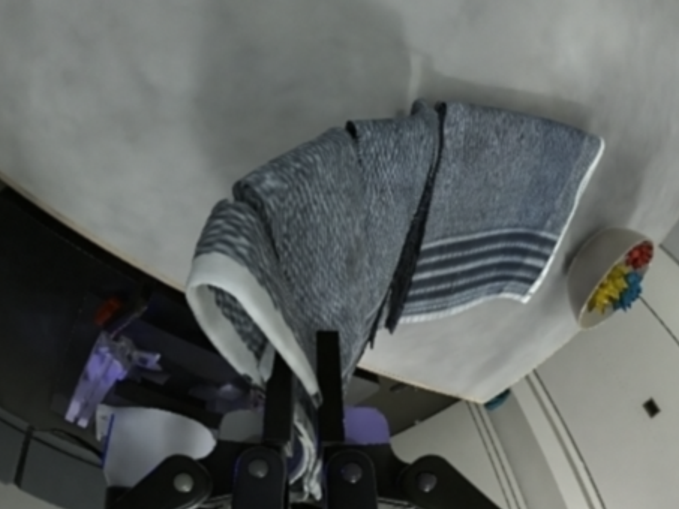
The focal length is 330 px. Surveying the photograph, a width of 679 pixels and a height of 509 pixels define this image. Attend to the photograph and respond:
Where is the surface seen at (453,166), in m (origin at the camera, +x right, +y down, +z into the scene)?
(0.088, -0.065, 0.239)

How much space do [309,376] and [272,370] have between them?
1.9 centimetres

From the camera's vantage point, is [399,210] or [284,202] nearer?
[284,202]

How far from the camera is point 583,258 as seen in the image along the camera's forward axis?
13.32 inches

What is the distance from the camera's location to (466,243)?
0.302m

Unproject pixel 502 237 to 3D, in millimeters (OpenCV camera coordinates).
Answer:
(165, -14, 310)

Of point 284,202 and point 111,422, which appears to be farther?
point 111,422

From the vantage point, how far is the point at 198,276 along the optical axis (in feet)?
0.199

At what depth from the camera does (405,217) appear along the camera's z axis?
191 mm

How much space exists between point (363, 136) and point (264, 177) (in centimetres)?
7.0

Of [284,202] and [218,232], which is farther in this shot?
[284,202]

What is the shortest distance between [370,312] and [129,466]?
333 mm

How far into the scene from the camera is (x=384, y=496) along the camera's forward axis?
68 mm

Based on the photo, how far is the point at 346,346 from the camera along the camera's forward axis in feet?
0.546

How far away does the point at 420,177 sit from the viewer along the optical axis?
0.580ft

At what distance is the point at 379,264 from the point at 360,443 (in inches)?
5.01

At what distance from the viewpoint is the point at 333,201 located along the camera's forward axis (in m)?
0.126
